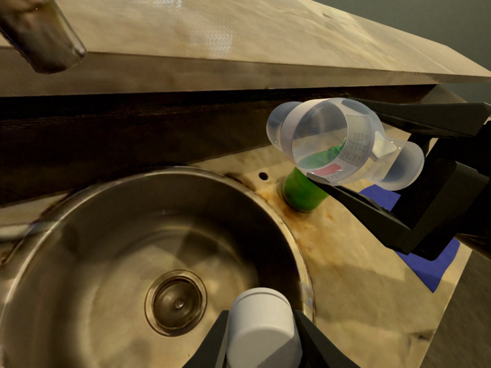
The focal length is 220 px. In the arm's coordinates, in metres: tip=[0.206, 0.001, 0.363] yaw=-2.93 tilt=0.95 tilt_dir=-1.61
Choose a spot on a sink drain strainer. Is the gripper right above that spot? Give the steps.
Sink drain strainer: at (173, 301)
Where the gripper would land: (179, 351)
Error right in the picture ≈ -0.025 m
Error up in the picture ≈ 0.074 m
Picture right, in the arm's axes = (cos(yaw), sin(yaw)) = (cos(-2.93), sin(-2.93)) = (-0.978, -0.210)
Picture up, in the arm's axes = (-sin(yaw), cos(yaw)) = (0.210, -0.978)
Move = error right × picture right + error up × picture up = -0.025 × (-0.978, -0.210) + 0.074 × (0.210, -0.978) = (0.040, -0.067) m
Target = tip + move = (0.206, 0.001) + (0.040, -0.067) = (0.246, -0.066) m
Distance to move = √(0.040² + (-0.067)²) = 0.078 m
Lined up (within 0.02 m)? 0.078 ≥ 0.02, so no
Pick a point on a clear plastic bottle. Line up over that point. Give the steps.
Clear plastic bottle: at (332, 150)
Where the gripper would land: (179, 351)
Error right in the picture ≈ 0.038 m
Error up in the picture ≈ 0.091 m
Picture right, in the arm's axes = (cos(yaw), sin(yaw)) = (cos(-2.93), sin(-2.93)) = (-0.978, -0.210)
Picture up, in the arm's axes = (-sin(yaw), cos(yaw)) = (0.210, -0.978)
Move = error right × picture right + error up × picture up = 0.038 × (-0.978, -0.210) + 0.091 × (0.210, -0.978) = (-0.018, -0.097) m
Target = tip + move = (0.206, 0.001) + (-0.018, -0.097) = (0.188, -0.096) m
Distance to move = √((-0.018)² + (-0.097)²) = 0.099 m
Already lined up (within 0.02 m)? 0.099 ≥ 0.02, so no
